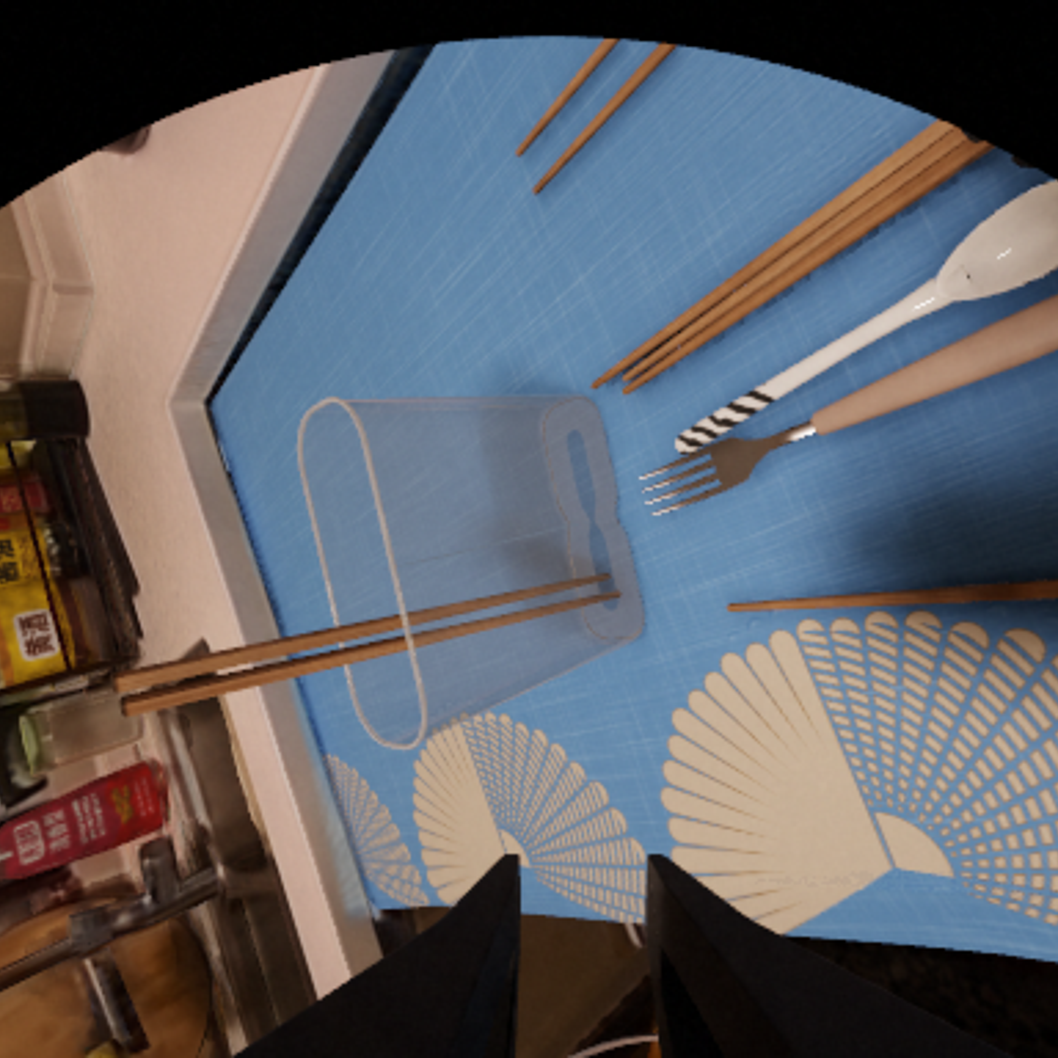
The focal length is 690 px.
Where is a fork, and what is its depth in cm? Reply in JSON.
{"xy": [1040, 329], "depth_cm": 22.2}
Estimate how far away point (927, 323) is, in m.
0.25
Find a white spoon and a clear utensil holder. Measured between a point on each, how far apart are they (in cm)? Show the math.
White spoon: at (1048, 230), depth ~ 22.0 cm
Clear utensil holder: at (530, 491), depth ~ 31.9 cm
Difference in the image plane ~ 18.5 cm
Depth difference = 31.9 - 22.0 = 9.9 cm
Distance = sqrt(difference in the image plane**2 + depth difference**2) = sqrt(18.5**2 + 9.9**2) = 21.0 cm
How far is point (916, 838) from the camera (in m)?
0.29
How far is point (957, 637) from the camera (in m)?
0.26
